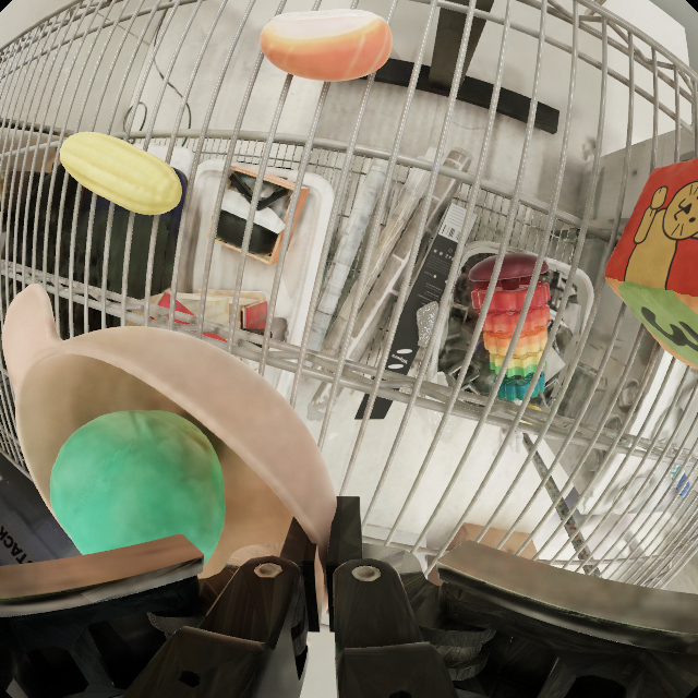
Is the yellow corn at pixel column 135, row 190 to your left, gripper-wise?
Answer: yes
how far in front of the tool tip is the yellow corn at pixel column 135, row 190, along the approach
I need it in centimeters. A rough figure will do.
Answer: 3
